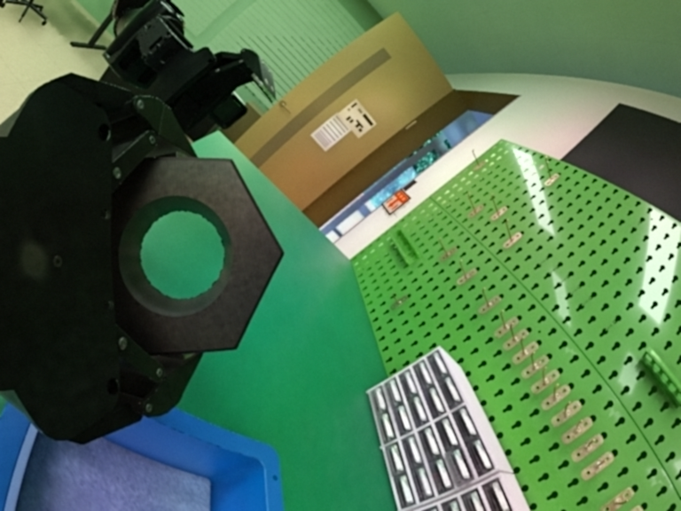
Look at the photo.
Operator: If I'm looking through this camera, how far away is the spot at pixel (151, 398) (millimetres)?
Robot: 88 millimetres from the camera.
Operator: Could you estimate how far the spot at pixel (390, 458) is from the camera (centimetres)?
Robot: I'd say 53.7 centimetres.
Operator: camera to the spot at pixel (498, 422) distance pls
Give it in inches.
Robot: Somewhere near 22.2 inches.
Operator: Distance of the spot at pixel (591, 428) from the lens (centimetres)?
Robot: Depth: 39.6 centimetres.
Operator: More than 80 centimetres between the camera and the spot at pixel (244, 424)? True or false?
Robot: False
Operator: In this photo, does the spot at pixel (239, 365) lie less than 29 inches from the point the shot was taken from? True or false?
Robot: True
